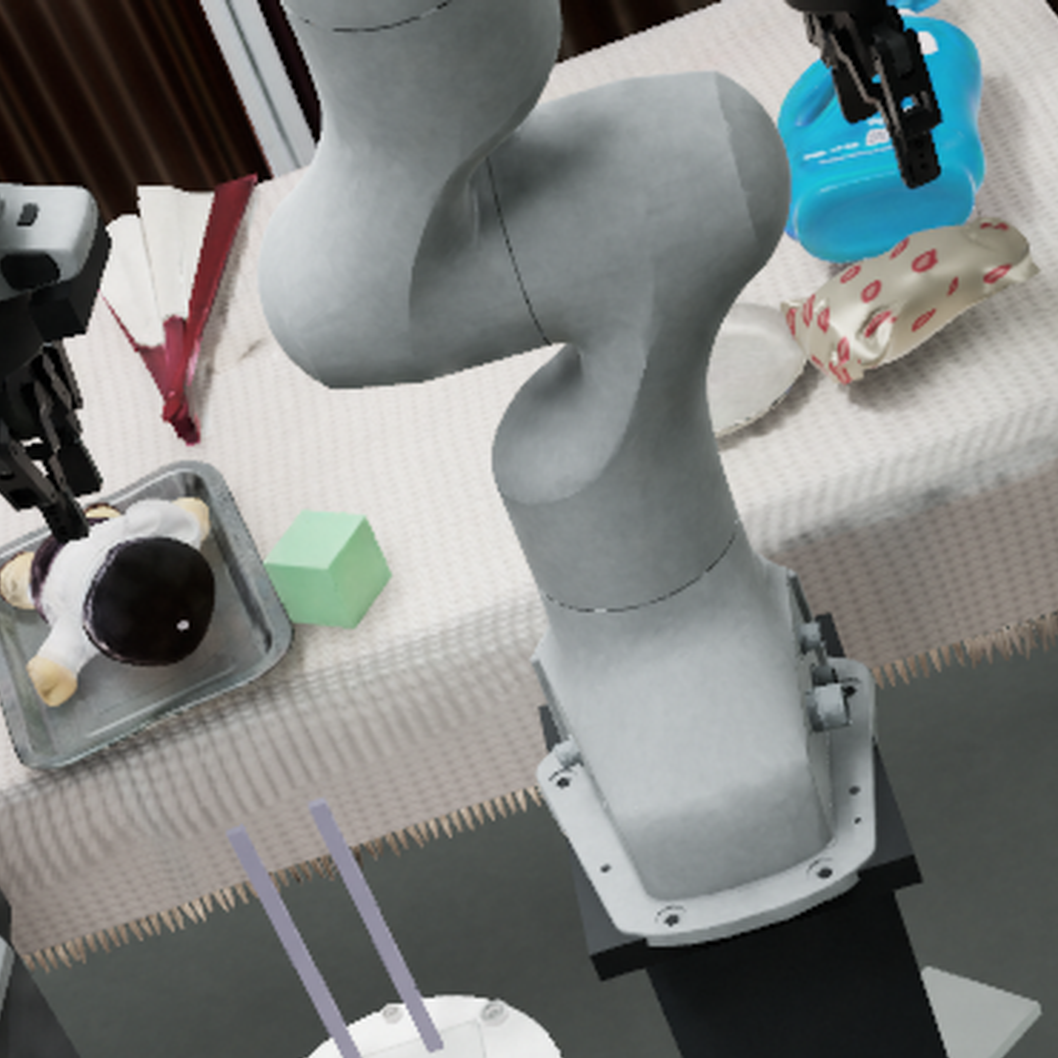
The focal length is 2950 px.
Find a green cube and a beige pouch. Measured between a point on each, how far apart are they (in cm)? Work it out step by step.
Green cube: pixel (335, 570), depth ~ 177.4 cm
Beige pouch: pixel (870, 310), depth ~ 176.2 cm
Gap in the image plane ~ 35.6 cm
Depth gap = 177.4 - 176.2 = 1.2 cm
Distance = sqrt(gap in the image plane**2 + depth gap**2) = sqrt(35.6**2 + 1.2**2) = 35.6 cm
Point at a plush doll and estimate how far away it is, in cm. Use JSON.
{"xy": [87, 587], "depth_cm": 183.1}
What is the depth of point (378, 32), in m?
1.22
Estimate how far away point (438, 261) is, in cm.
133.4
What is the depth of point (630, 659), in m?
1.49
